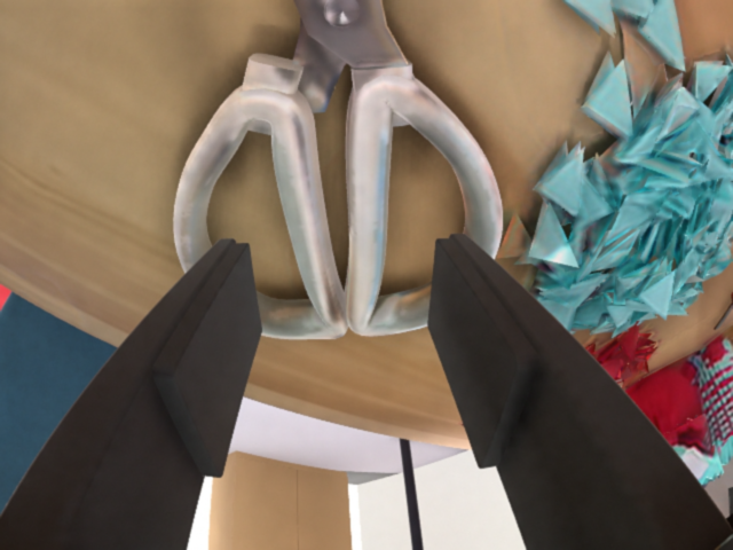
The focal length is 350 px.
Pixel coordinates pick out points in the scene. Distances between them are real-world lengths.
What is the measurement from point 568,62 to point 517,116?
21mm

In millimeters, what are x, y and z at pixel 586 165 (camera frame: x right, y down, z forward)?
(63, -31, 84)

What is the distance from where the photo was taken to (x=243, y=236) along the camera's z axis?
0.103 meters

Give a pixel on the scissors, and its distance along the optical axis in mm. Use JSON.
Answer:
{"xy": [299, 91], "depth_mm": 69}

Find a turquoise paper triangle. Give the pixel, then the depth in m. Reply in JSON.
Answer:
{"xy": [707, 76], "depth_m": 0.061}

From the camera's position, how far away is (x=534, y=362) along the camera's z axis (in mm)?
37

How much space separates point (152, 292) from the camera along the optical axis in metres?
0.117

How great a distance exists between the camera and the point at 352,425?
220mm

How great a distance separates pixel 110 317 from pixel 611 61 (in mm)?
200

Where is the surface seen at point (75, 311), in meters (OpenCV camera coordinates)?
(-0.132, 0.016, 0.122)

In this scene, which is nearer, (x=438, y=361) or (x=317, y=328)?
(x=317, y=328)

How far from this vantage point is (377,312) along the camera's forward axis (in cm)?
11.8

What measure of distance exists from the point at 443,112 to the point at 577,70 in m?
0.044

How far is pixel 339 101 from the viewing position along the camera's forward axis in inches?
3.00

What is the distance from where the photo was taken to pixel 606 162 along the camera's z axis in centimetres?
8.3

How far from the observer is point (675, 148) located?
7.2 cm

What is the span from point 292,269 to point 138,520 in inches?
3.68

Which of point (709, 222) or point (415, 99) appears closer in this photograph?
point (415, 99)
